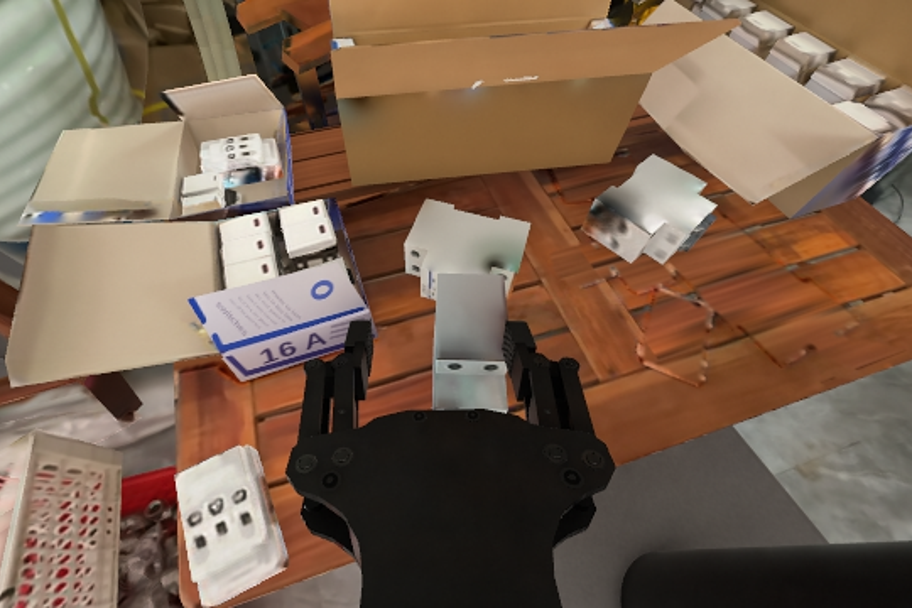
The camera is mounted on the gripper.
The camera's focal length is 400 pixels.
Q: How far is point (203,303) from the end effector fingertips?
1: 3.3 centimetres
2: 14.3 centimetres
3: 6.9 centimetres
4: 29.8 centimetres
A: 2
Q: The distance from the gripper fingertips to the circuit breaker at (642,220) is what?
1: 14.9 centimetres
2: 8.9 centimetres
3: 24.9 centimetres
4: 41.6 centimetres
A: 3
Q: which way to nudge the arm for the small open cardboard box at (132,294), left or right
1: right
2: left
A: 2
Q: Along the direction of approach, how far does the small open cardboard box at (132,294) lie ahead of the tips?
1: 8.5 centimetres
2: 5.7 centimetres
3: 3.9 centimetres
4: 2.6 centimetres
A: 1
Q: Estimate how far point (845,107) sits to the left or right of the gripper tips.
1: left: 35.0 centimetres
2: right: 35.0 centimetres
A: 2
Q: What's the horizontal offset of point (693,556) from the tool tip in this view?
1: left: 26.4 centimetres
2: right: 26.4 centimetres
A: 2
Q: How much farther forward along the gripper's pointing direction is point (845,107) than the fingertips?
1: 16.1 centimetres
2: 11.3 centimetres
3: 23.0 centimetres
A: 3
